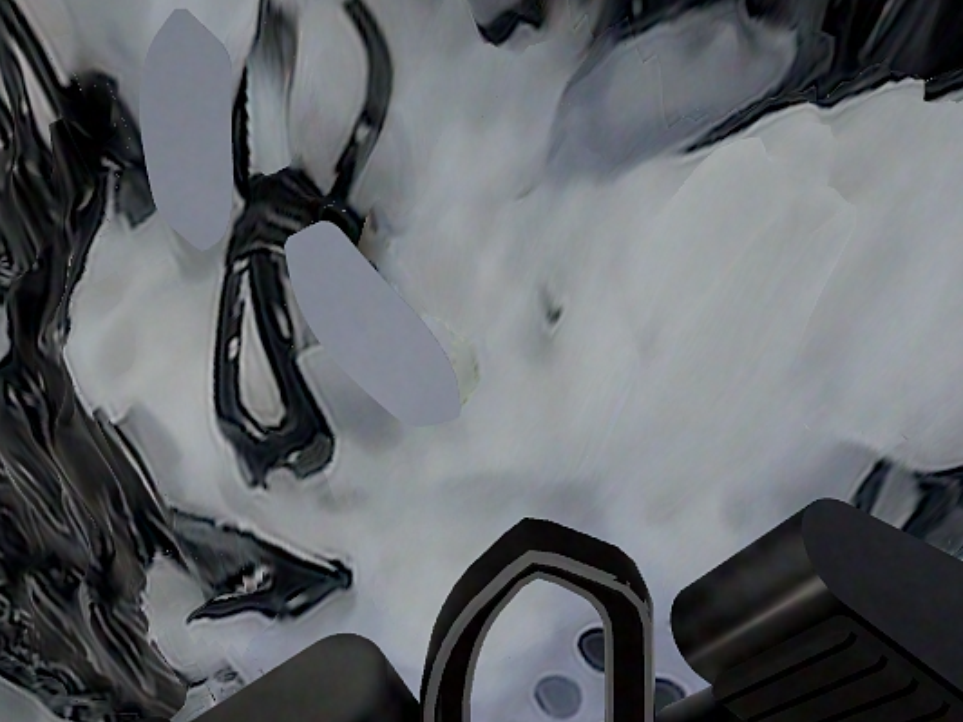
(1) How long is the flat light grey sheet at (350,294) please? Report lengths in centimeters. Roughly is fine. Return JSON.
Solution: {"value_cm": 6}
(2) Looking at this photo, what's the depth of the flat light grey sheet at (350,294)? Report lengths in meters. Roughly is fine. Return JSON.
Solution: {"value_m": 0.18}
